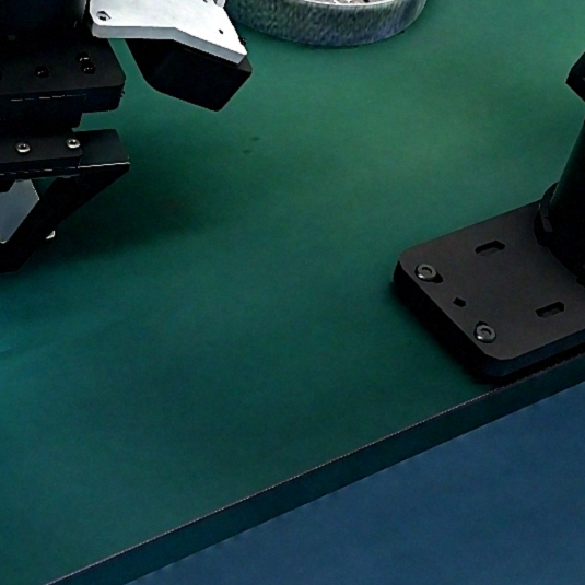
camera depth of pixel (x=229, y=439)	1002mm
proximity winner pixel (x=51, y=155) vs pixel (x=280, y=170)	pixel (x=51, y=155)
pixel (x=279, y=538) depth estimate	2088mm
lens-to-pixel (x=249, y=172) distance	1120mm
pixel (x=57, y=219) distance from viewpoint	1023mm
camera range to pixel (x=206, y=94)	1032mm
